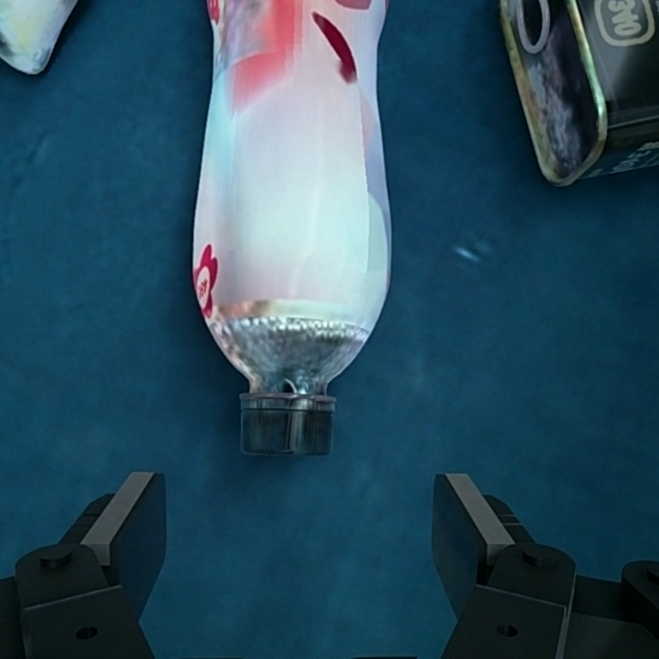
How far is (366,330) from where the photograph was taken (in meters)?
0.213

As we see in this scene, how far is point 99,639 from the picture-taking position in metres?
0.077

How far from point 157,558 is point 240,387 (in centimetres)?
11.2

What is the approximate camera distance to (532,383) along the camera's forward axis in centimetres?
25.8

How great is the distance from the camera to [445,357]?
0.258 metres

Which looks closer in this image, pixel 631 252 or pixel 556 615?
pixel 556 615

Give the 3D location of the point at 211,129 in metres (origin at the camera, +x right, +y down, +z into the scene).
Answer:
(-0.040, -0.068, 0.221)

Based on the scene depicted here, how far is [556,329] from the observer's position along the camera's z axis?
0.860 feet

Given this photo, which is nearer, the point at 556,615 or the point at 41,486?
the point at 556,615

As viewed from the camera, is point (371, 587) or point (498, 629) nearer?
point (498, 629)

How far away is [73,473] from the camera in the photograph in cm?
24.3

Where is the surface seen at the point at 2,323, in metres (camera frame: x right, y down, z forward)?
(-0.126, -0.002, 0.251)

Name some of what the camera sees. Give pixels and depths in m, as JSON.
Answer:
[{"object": "plastic bottle", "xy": [324, 176], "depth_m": 0.198}]

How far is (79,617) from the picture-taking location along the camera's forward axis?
8.2 cm

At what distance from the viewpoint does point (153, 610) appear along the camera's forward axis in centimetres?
23.7

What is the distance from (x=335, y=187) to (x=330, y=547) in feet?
0.435

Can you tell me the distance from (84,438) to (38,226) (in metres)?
0.085

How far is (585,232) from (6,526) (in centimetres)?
25.2
